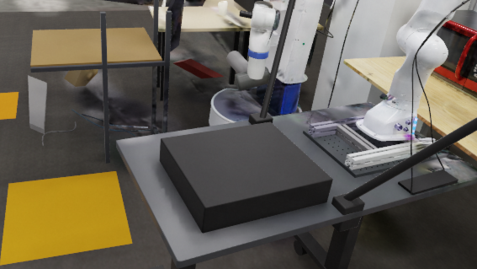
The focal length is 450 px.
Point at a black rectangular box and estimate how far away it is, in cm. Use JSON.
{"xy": [240, 191], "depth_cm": 124.4}
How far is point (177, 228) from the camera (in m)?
1.223
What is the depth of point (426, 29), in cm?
155.0
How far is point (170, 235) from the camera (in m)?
1.196
